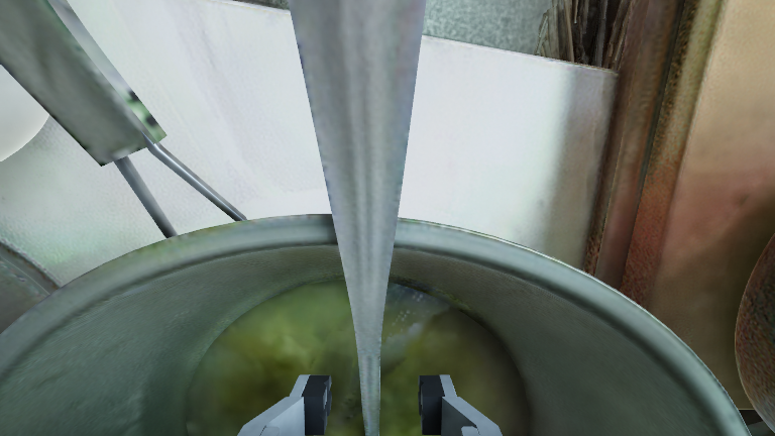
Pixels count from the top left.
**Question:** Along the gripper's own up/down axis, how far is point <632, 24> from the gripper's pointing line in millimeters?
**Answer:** 178 mm up

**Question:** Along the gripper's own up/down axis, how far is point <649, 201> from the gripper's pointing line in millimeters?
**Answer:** 88 mm up

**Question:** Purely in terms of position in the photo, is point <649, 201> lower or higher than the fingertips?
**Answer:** higher

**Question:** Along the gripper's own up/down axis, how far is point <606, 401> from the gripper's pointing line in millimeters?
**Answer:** 13 mm down

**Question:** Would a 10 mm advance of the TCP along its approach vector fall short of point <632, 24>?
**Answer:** yes

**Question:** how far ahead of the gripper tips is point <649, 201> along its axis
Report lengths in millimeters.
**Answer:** ~28 mm

